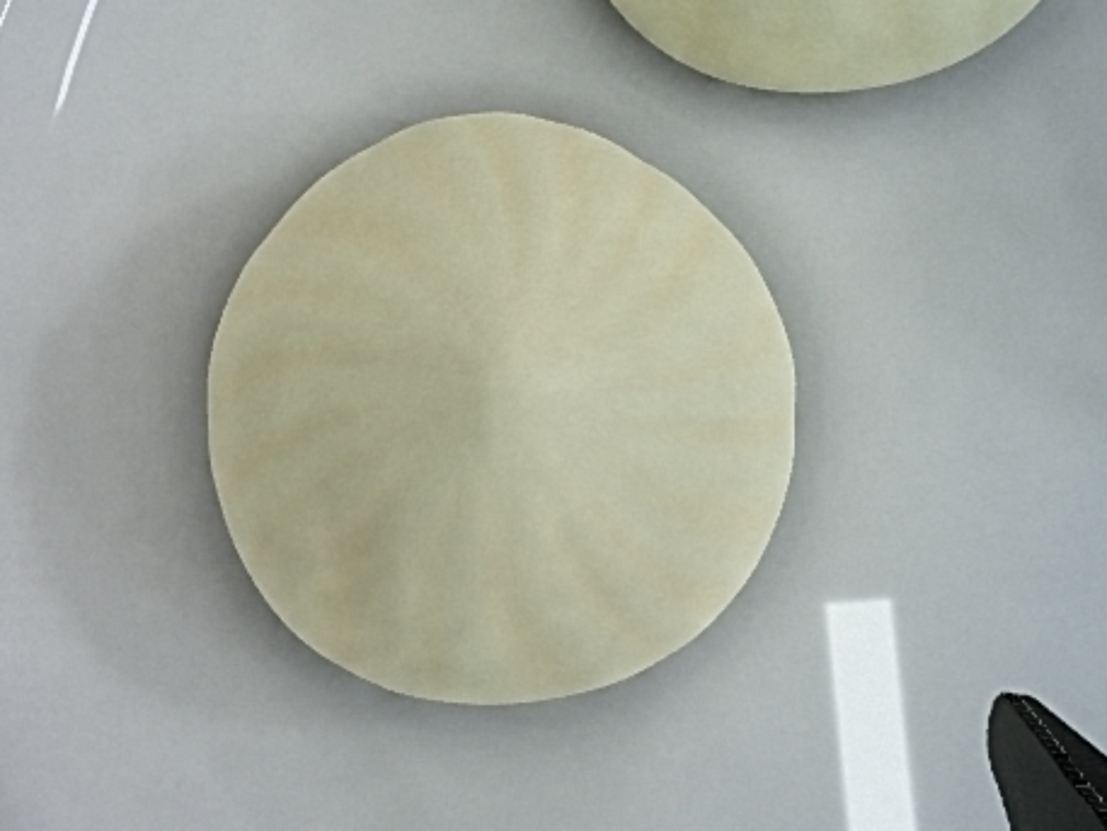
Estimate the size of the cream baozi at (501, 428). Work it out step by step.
Real size ≈ 7.9 cm
Opposite edges: (501, 111), (501, 705)
Size in pixels = 705 - 111 = 594 px
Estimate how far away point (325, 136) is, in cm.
21.7
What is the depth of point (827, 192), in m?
0.22
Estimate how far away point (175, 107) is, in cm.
21.4
